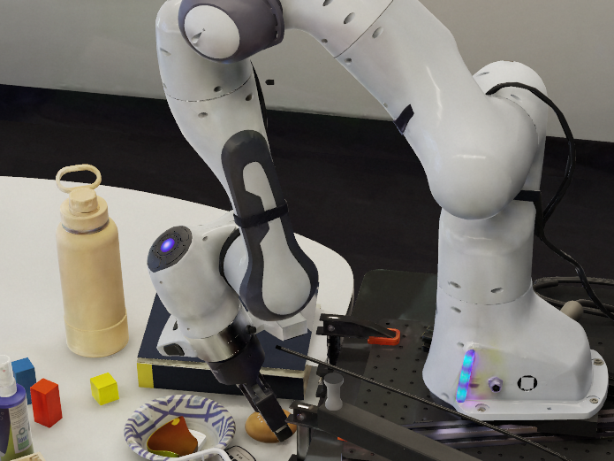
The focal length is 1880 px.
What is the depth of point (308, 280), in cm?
233.2
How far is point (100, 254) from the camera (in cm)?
266.3
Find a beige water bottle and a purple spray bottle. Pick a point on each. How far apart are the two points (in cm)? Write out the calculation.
Beige water bottle: at (87, 250), depth ≈ 265.5 cm
Purple spray bottle: at (6, 446), depth ≈ 248.6 cm
Gap across the image ≈ 28.4 cm
Depth gap = 265.5 - 248.6 = 16.9 cm
Straight-line distance = sqrt(gap across the image^2 + depth gap^2) = sqrt(28.4^2 + 16.9^2) = 33.0 cm
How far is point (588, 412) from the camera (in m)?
2.25
